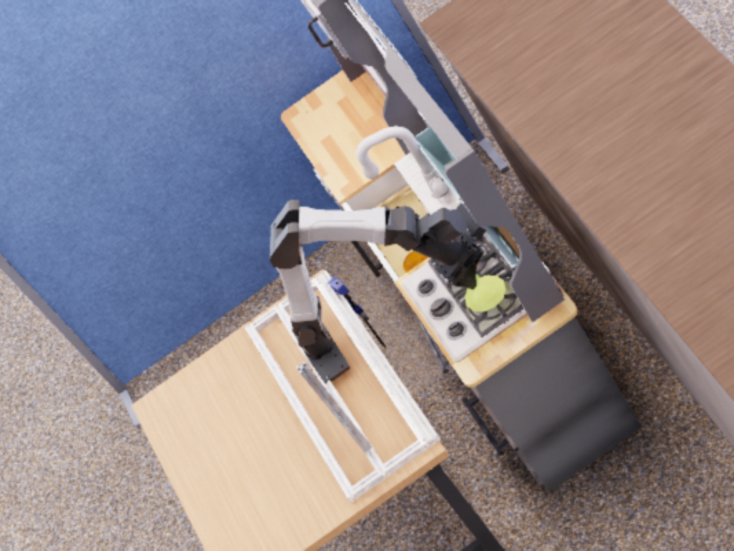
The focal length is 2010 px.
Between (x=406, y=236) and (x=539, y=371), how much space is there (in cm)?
49.4

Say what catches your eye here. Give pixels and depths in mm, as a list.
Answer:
- black bar handle [468,404]: 4789 mm
- tap spout [367,163]: 4564 mm
- green plate [485,292]: 4396 mm

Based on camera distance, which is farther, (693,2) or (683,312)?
(693,2)

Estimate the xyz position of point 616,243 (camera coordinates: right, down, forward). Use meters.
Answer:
(0.517, -0.067, 4.173)

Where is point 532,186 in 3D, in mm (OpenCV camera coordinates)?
(414, -223, 5038)

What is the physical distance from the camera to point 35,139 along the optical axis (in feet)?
15.948

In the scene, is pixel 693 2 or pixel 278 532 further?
pixel 693 2

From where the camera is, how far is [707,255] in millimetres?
4054

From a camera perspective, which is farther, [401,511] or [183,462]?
[401,511]

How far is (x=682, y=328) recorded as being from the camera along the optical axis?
3974mm

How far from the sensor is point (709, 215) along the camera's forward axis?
4111 mm

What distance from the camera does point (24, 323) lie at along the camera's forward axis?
5840 millimetres

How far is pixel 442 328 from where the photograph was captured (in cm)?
441.8

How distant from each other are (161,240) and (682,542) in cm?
159.1

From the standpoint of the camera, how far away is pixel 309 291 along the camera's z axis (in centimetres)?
434.4

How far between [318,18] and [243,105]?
635 millimetres

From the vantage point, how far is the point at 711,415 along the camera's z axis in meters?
4.590

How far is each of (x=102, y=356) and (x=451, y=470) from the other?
3.516ft
